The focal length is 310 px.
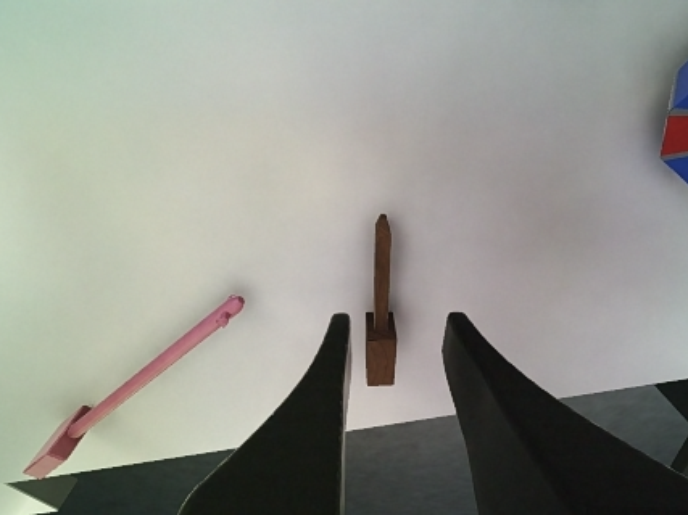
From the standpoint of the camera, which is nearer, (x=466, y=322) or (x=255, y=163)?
(x=466, y=322)

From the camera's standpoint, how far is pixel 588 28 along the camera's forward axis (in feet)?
0.310

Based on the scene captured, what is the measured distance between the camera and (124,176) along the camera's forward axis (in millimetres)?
125

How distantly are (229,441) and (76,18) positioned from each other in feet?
0.790

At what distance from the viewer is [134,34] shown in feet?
0.329

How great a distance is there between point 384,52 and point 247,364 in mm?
166

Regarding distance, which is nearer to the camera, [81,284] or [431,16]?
[431,16]

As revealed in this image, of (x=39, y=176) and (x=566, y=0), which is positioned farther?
(x=39, y=176)

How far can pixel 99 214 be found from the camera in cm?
13.4

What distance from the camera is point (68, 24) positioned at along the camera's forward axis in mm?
100

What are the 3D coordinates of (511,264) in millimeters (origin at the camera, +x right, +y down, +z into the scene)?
(78, 3, 142)

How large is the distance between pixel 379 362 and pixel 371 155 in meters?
0.094

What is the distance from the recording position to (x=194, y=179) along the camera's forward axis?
125 mm

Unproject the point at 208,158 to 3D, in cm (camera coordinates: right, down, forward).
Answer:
(-5.0, -3.7, 12.0)

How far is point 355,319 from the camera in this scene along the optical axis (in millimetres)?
162

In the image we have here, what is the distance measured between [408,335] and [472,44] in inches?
5.12

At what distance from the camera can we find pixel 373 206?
0.128 meters

